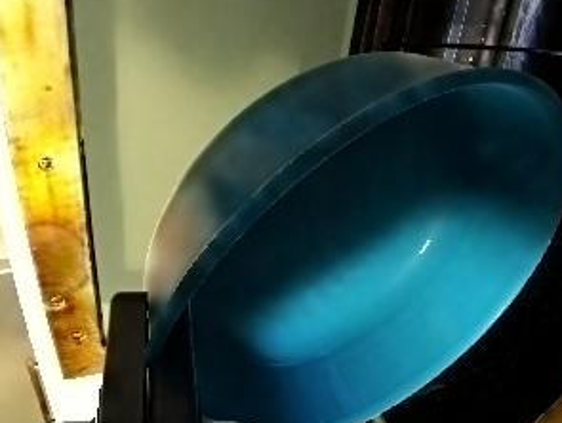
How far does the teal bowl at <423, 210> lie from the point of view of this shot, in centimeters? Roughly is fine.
15 cm from the camera.

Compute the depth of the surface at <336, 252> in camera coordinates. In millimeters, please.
Approximately 146 mm.

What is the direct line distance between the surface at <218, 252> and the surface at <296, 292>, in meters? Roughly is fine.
~0.08 m

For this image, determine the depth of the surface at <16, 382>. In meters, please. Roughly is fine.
Somewhere near 1.06 m.

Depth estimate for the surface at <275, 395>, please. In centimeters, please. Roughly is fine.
Around 14 cm.

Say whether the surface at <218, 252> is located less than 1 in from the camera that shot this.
no

